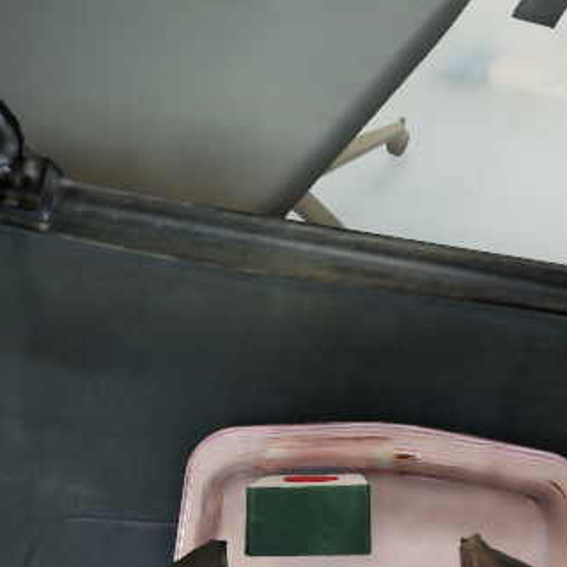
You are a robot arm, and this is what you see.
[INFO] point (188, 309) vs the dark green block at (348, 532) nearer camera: dark green block at (348, 532)
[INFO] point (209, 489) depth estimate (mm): 140
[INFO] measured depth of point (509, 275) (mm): 169
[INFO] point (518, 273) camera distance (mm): 169
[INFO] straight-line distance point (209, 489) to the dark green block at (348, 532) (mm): 58
